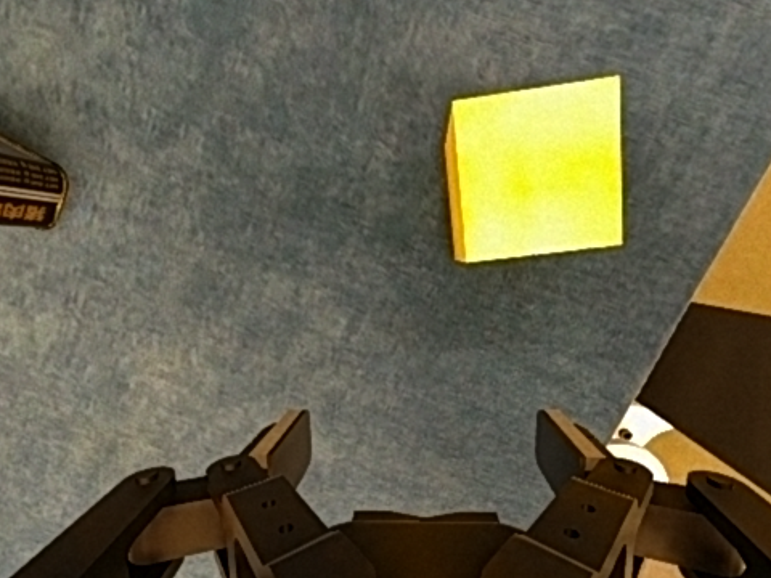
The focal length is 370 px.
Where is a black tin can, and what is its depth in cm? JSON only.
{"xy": [24, 190], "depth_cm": 22.6}
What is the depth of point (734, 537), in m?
0.07
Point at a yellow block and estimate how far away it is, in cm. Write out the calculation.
Pixel: (534, 156)
Edge pixels: (448, 179), (619, 160)
Apparent size = √((619 - 448)² + (179 - 160)²) = 172 px
Actual size ≈ 7.7 cm
Distance = focal length · actual size / apparent size = 370 · 7.7 / 172 = 16.6 cm
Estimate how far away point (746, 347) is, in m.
0.36
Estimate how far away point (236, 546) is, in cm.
7.6
